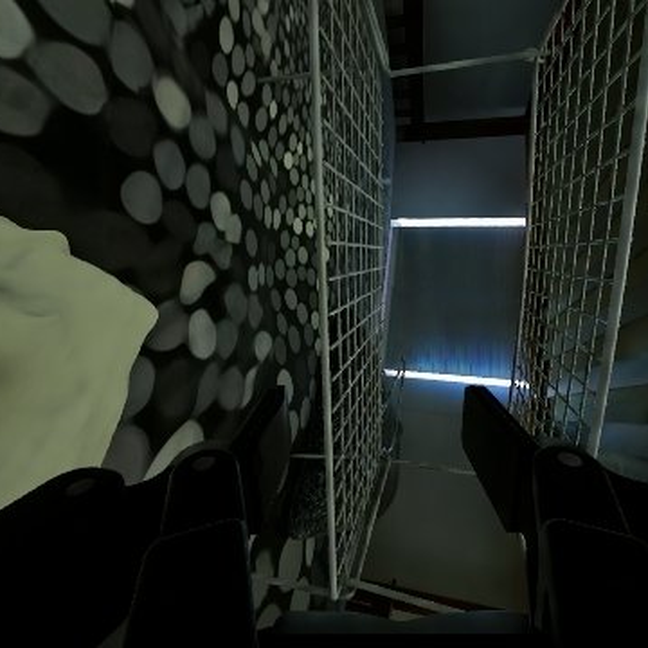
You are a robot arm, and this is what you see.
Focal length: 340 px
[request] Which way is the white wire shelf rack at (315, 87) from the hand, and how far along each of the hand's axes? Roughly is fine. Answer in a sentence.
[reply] You'd move 1 inch left, 6 inches up and 6 inches forward.
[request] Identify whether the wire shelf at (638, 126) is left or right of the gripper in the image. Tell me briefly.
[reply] Right, that's it.
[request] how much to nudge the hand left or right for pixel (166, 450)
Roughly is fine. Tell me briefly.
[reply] Maybe 7 inches left.
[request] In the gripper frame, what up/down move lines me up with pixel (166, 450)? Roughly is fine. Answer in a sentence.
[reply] The gripper's vertical error to pixel (166, 450), expressed in its own frame, is 5 inches down.
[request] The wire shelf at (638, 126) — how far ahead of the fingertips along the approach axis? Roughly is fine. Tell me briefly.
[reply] About 4 inches, forward only.
